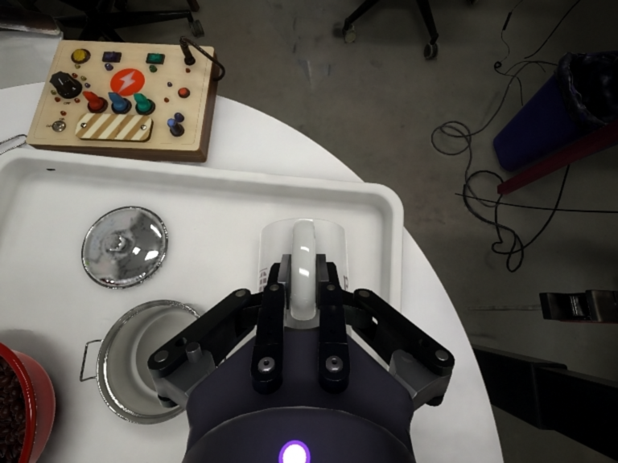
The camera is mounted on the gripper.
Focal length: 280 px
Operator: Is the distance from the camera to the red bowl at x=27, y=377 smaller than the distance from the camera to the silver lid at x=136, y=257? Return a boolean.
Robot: True
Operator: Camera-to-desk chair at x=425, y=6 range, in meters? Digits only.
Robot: 1.239
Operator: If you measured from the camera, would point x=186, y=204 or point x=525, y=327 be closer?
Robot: point x=186, y=204
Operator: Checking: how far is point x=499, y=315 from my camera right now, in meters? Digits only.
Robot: 1.014
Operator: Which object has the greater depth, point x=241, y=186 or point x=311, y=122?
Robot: point x=311, y=122
